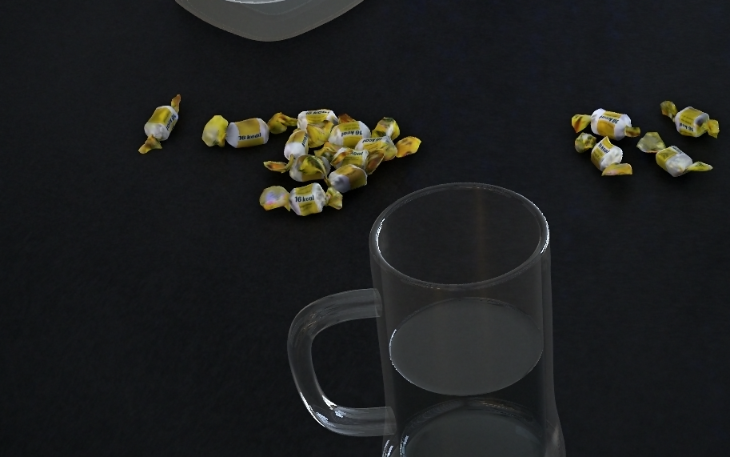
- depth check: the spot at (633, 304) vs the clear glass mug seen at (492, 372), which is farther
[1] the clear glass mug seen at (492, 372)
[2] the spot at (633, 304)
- 2
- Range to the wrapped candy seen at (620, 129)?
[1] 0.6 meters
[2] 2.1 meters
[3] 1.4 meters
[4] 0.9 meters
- 3
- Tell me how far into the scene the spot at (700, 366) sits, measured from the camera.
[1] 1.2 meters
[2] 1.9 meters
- 1
